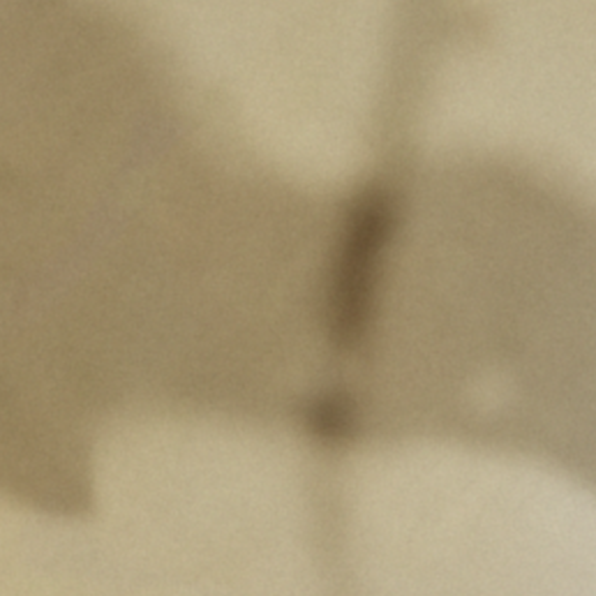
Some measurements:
depth reading for point <5, 278>	0.219 m
dist point <345, 329> to point <5, 278>	0.052 m
point <26, 317> observed depth	0.219 m
point <24, 511> distance to camera	0.224 m
measured distance point <287, 204> to point <259, 259>	0.009 m
viewer distance to point <287, 204>	0.216 m
